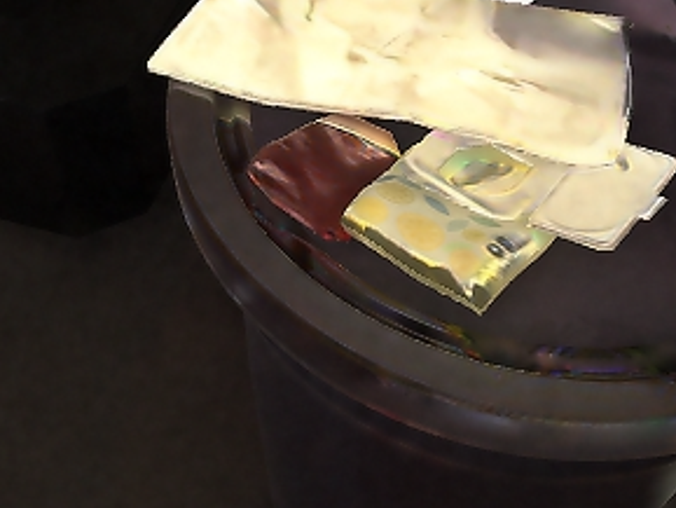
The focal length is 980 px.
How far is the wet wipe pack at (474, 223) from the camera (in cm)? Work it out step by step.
Actual size ~ 15.3 cm
Edge pixels: (341, 215), (626, 233)
Size in pixels = sqrt((626 - 341)**2 + (233 - 215)**2) = 286 px
Distance from the camera = focal length * actual size / size in pixels = 980 * 15.3 / 286 = 52.4 cm
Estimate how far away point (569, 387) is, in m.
0.508
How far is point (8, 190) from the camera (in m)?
1.121
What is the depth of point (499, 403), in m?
0.498
